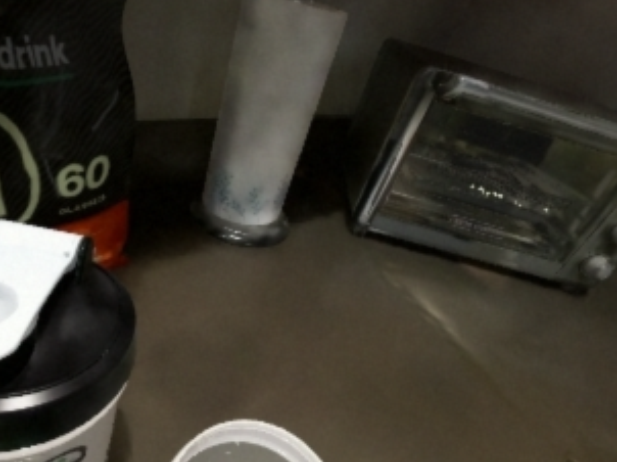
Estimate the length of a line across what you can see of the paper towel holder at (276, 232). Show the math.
Physical size ≈ 15.3 cm
Edges: (190, 212), (287, 235)
Size in pixels = √((287 - 190)² + (235 - 212)²) = 100 px
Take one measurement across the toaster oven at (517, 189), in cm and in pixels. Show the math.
Physical size ≈ 32.8 cm
Edges: (494, 265), (550, 86)
Size in pixels = √((550 - 494)² + (265 - 86)²) = 188 px
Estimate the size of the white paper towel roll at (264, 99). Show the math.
Physical size ≈ 27.8 cm
Edges: (227, 220), (296, 0)
Size in pixels = √((296 - 227)² + (220 - 0)²) = 231 px
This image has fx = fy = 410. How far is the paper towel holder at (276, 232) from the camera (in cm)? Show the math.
Depth = focal length × physical size / size in pixels = 410 × 15.3 / 100 = 62.7 cm
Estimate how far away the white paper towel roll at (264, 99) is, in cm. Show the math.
Depth = focal length × physical size / size in pixels = 410 × 27.8 / 231 = 49.3 cm
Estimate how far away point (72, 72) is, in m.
0.355
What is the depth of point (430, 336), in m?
0.540
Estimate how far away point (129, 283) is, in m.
0.478
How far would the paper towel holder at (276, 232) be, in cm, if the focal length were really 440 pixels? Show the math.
Depth = focal length × physical size / size in pixels = 440 × 15.3 / 100 = 67.3 cm
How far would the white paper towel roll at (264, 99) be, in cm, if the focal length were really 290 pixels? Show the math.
Depth = focal length × physical size / size in pixels = 290 × 27.8 / 231 = 34.9 cm
